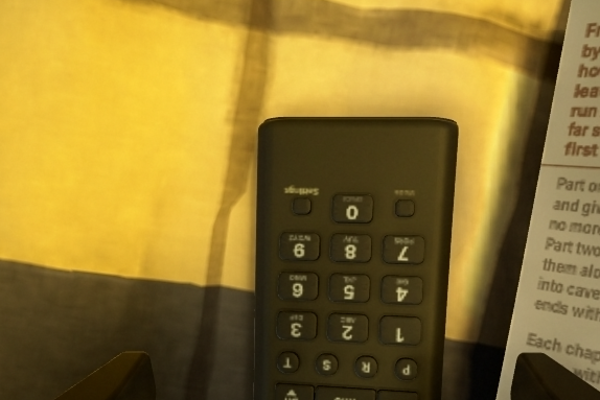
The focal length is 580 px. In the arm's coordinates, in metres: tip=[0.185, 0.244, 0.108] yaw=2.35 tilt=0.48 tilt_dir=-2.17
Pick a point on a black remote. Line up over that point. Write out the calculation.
Black remote: pixel (344, 192)
Spot straight below the gripper: (349, 344)
Error right in the image ≈ -0.002 m
Error up in the image ≈ 0.037 m
Image right, in the arm's axes = (cos(yaw), sin(yaw)) = (cos(2.35), sin(2.35)) = (-0.703, 0.711)
Image up, in the arm's axes = (-sin(yaw), cos(yaw)) = (-0.711, -0.703)
Move = error right × image right + error up × image up = -0.002 × (-0.703, 0.711) + 0.037 × (-0.711, -0.703) = (-0.025, -0.027) m
Goal = tip + move = (0.185, 0.244) + (-0.025, -0.027) = (0.160, 0.217) m
Length of the move = √((-0.025)² + (-0.027)²) = 0.037 m
Lined up before the move (within 0.02 m)? 0.037 ≥ 0.02, so no
